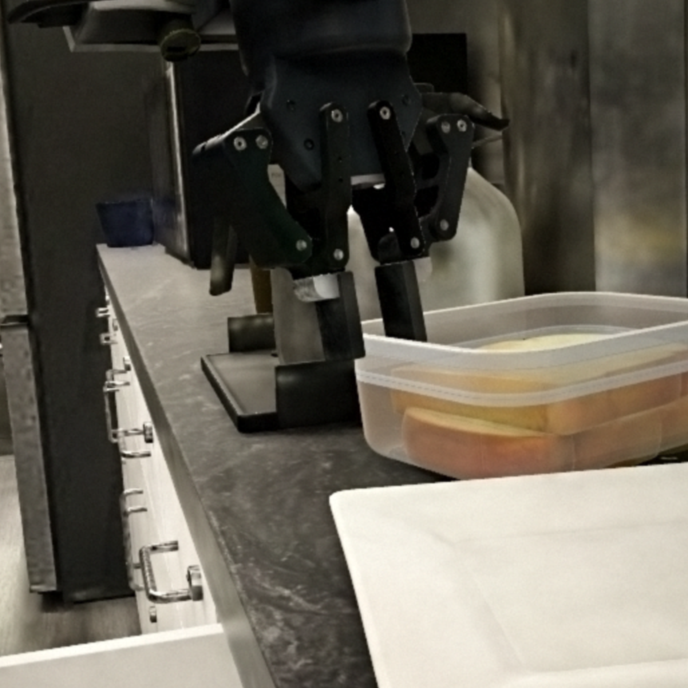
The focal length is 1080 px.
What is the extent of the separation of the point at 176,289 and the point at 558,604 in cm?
109.3

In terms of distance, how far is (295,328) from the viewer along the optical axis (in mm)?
658

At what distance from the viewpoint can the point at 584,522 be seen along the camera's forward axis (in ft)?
1.252

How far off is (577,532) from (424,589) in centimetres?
8.6

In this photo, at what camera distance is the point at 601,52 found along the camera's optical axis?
629 millimetres

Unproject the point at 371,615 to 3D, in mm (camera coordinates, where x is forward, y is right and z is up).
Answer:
(288, 7, -73)

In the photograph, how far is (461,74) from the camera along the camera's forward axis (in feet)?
5.563

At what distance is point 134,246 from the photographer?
2280 millimetres

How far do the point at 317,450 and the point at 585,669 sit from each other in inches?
11.17

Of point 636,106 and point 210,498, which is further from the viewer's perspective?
point 636,106

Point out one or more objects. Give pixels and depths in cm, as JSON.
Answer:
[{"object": "white square plate", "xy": [633, 620], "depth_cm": 30.1}]

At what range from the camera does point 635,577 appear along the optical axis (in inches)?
13.11

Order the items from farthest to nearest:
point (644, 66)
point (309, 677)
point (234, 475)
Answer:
1. point (644, 66)
2. point (234, 475)
3. point (309, 677)

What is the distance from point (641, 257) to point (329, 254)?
264mm

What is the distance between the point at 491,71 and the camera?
168.6 centimetres

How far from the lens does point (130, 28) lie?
500 mm

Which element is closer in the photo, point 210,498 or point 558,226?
point 210,498

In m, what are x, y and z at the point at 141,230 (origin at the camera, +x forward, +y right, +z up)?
(2.270, -0.426, 0.237)
